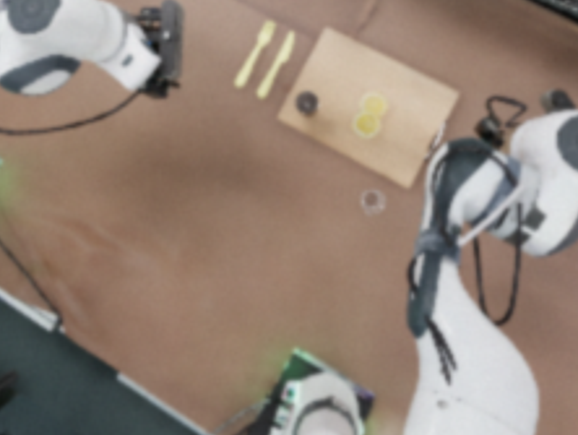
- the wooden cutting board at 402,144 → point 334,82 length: 203 mm
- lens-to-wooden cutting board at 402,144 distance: 1173 mm
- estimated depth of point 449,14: 1148 mm
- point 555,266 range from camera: 1196 mm
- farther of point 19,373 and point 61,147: Point 19,373
